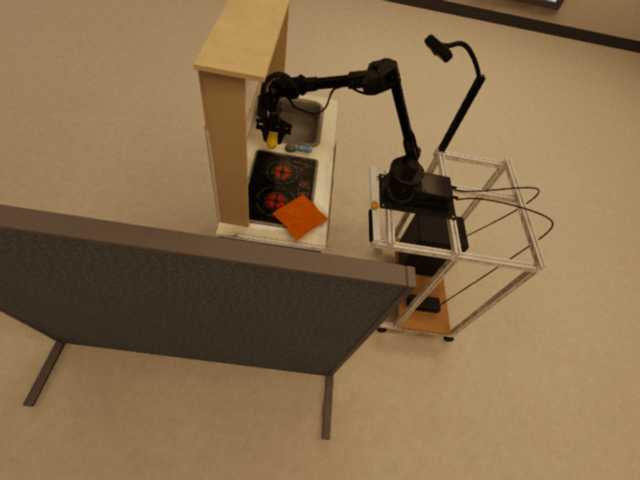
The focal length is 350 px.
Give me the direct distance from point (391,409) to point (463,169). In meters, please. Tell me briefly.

Best guess: 1.53 m.

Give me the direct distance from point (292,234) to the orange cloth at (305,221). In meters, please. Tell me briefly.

Best guess: 0.05 m.

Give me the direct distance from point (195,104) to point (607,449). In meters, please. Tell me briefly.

Best guess: 2.65 m.

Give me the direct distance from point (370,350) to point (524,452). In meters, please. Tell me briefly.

Best guess: 0.67 m.

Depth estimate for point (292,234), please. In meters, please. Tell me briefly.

I'd say 0.91 m.

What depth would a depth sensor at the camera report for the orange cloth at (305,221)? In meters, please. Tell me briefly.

It's about 0.93 m away.

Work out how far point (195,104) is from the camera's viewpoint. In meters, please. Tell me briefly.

2.20 m from the camera.

